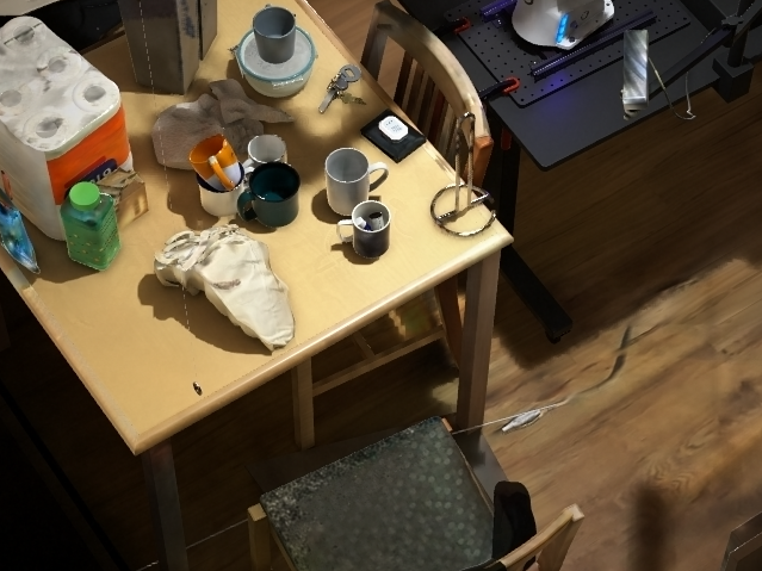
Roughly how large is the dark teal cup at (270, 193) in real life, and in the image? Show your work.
Real span ≈ 13.0 cm
Edges: (263, 224), (279, 162)
Span in the image = sqrt((279 - 263)^2 + (224 - 162)^2) = 64 px
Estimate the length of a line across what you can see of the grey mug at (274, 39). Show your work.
Real span ≈ 12.1 cm
Edges: (274, 5), (274, 64)
Span in the image = 64 - 5 = 59 px
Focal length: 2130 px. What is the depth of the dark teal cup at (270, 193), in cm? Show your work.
Depth = focal length * real span / span in the image = 2130 * 13.0 / 64 = 432.7 cm
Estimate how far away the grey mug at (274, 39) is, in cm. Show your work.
Depth = focal length * real span / span in the image = 2130 * 12.1 / 59 = 436.8 cm
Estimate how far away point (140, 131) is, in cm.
444.4
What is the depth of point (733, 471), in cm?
493.8
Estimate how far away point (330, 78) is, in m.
4.544
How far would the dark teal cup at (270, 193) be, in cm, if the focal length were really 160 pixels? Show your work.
Depth = focal length * real span / span in the image = 160 * 13.0 / 64 = 32.5 cm
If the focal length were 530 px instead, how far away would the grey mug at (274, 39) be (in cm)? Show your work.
Depth = focal length * real span / span in the image = 530 * 12.1 / 59 = 108.7 cm
